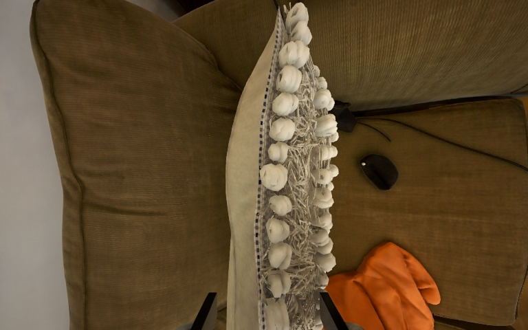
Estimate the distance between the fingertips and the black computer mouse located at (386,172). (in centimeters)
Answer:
42.2cm
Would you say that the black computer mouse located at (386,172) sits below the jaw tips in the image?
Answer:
no
